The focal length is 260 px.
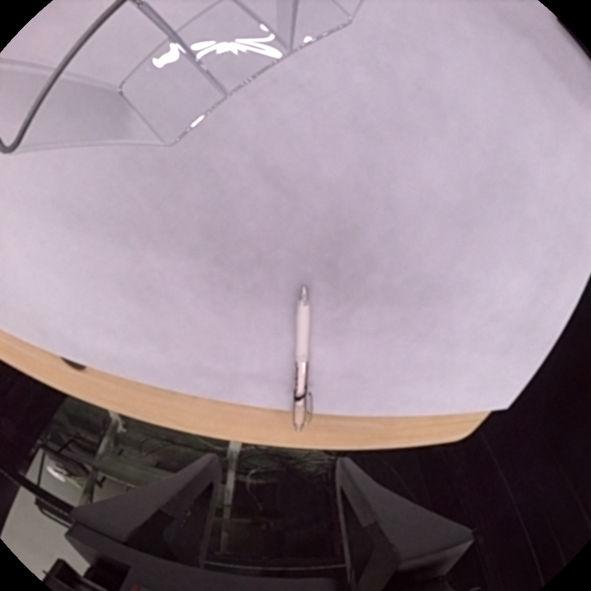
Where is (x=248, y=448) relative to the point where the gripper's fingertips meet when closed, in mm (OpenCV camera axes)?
(-273, 830, 1270)

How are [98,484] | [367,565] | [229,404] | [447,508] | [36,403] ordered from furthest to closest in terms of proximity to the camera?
[98,484], [447,508], [36,403], [229,404], [367,565]

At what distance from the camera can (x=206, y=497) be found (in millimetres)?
89

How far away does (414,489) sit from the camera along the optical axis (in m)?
1.02

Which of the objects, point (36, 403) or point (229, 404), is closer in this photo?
point (229, 404)

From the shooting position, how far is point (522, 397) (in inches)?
32.86

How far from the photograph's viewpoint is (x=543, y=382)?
746 mm

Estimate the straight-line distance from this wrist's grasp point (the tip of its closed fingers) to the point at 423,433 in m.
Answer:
0.27

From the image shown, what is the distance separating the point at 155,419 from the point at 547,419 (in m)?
1.34

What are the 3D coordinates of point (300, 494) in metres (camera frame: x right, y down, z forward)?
(0.034, 1.234, 1.313)

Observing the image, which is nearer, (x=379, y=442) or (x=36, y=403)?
(x=379, y=442)

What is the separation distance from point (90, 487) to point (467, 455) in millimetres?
2093

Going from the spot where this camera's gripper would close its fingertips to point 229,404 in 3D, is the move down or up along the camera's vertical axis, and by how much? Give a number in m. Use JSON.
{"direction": "down", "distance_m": 0.022}

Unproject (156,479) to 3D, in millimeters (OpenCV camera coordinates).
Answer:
(-748, 993, 1036)

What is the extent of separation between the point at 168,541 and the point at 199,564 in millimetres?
1826

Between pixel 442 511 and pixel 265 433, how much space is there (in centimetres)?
136.8

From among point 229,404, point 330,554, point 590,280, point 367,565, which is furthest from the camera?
point 330,554

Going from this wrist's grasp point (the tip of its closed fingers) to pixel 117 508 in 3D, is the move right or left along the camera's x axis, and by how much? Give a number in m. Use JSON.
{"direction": "left", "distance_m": 0.042}

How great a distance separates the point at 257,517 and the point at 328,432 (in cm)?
183.9

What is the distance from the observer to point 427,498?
97.4cm

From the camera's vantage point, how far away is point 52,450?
905 mm

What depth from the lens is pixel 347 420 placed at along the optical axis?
25.7cm

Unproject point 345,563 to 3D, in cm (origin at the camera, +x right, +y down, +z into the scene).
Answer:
(15.3, 82.2, 49.9)

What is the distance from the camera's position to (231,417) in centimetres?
24.8

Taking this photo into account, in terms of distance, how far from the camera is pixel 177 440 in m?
1.35

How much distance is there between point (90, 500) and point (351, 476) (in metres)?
1.80

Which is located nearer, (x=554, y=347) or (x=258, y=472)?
(x=554, y=347)
